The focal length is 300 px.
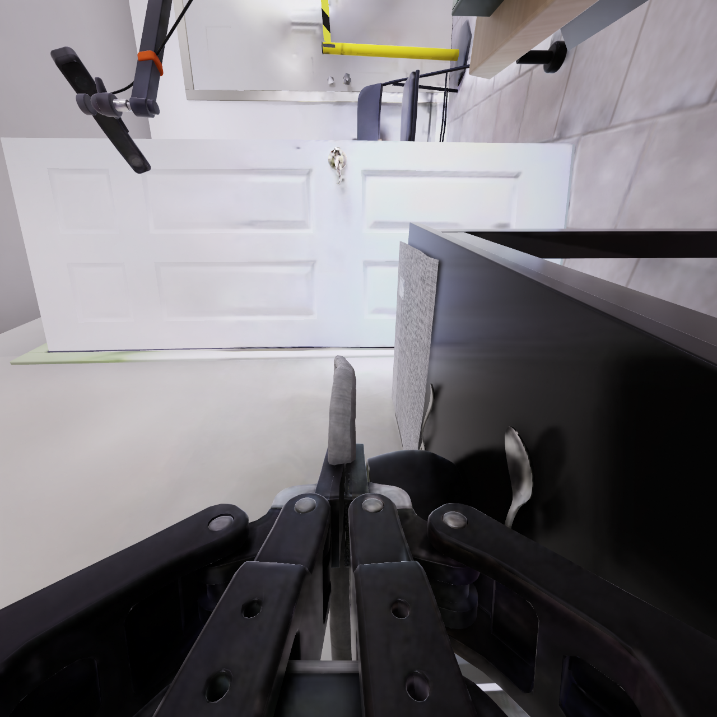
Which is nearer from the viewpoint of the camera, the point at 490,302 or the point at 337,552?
the point at 337,552

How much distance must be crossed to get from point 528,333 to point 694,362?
0.10 m

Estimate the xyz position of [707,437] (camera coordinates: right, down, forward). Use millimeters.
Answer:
(128, 29, 109)

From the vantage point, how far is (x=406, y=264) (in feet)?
2.04

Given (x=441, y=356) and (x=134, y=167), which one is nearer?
(x=441, y=356)

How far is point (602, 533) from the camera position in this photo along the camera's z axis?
156 mm

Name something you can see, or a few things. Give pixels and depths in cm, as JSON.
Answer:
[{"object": "small grey quilted mat", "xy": [342, 376], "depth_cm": 12.0}, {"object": "large grey woven placemat", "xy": [414, 385], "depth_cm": 58.9}, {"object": "silver spoon", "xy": [523, 492], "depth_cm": 21.8}]

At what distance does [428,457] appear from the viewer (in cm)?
35.0

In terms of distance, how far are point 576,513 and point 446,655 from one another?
0.19 m

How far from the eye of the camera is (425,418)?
47.8 centimetres

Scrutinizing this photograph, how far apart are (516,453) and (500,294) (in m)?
0.13

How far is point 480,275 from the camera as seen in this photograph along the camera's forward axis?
0.29 metres

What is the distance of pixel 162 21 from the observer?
0.46 metres

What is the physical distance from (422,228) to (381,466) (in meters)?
0.39

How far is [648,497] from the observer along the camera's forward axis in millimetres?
131

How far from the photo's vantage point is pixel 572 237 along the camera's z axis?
575 mm

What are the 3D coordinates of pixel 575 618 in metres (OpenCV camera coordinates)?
(0.034, 0.040, 0.046)

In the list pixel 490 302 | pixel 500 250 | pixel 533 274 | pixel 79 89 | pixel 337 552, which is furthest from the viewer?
pixel 79 89
